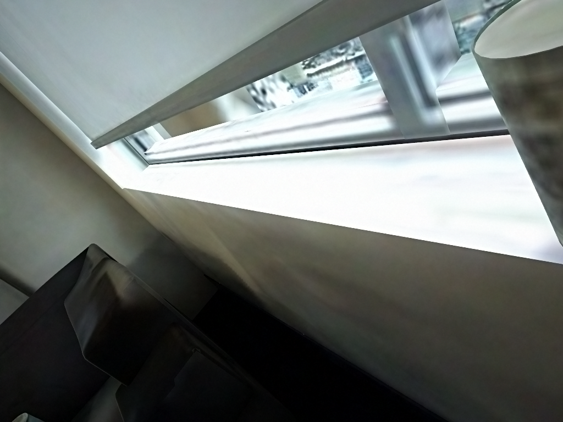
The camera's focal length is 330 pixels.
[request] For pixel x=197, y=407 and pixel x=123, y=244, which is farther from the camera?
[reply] Pixel x=123, y=244.
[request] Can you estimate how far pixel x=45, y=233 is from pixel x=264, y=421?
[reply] 1.27 m.
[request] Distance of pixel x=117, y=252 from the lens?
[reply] 1.70 m.
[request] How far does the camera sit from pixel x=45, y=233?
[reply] 1.51 m.
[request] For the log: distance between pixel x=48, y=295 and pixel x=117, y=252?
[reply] 0.44 m.
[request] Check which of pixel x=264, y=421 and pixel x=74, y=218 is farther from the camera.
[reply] Pixel x=74, y=218.
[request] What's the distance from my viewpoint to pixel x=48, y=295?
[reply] 1.29 m.
